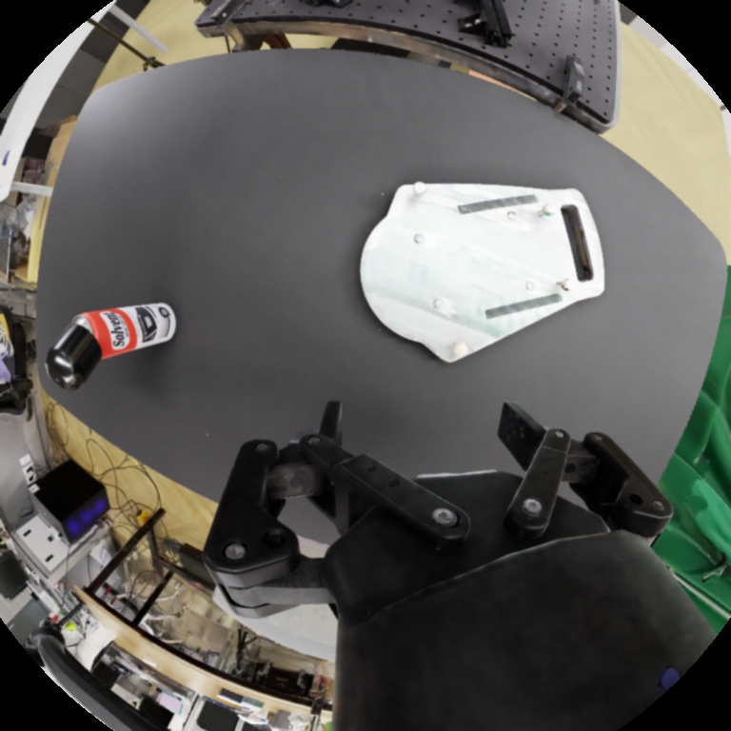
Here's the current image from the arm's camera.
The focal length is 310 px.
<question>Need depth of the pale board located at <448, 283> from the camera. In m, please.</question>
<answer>0.291</answer>
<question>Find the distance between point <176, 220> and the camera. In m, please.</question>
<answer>0.318</answer>
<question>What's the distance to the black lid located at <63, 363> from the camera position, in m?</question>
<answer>0.176</answer>
